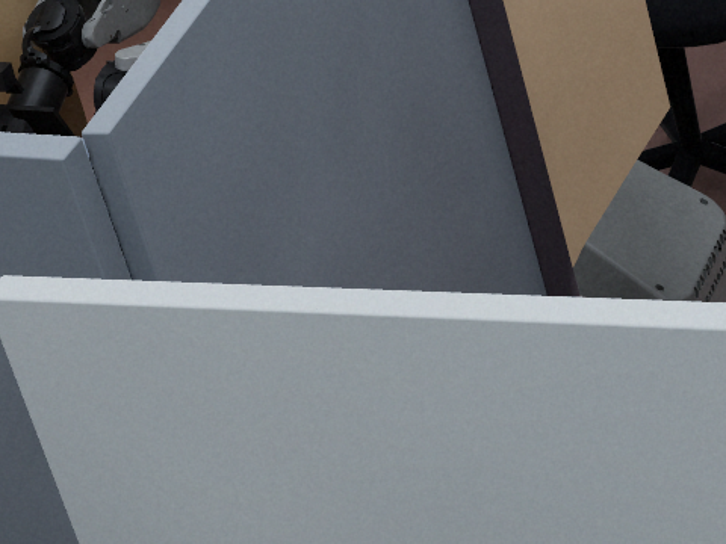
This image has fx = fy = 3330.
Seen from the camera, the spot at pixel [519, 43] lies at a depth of 3.40 m.
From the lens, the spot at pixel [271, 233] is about 2.87 m away.
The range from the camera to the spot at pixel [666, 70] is 4.73 m.
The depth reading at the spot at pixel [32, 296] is 2.45 m.
